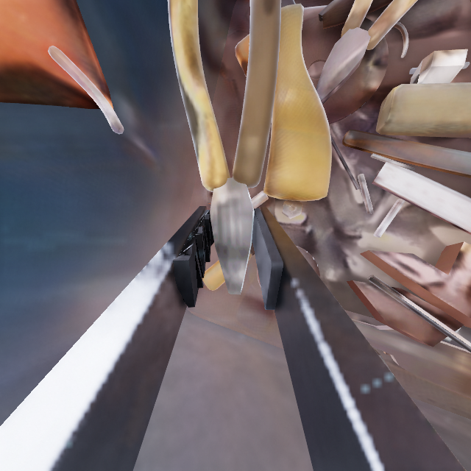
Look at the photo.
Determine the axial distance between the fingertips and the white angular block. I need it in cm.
Approximately 5.3 cm.
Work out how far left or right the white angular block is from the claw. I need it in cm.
13.4 cm to the right.
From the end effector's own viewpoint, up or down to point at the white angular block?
Up.
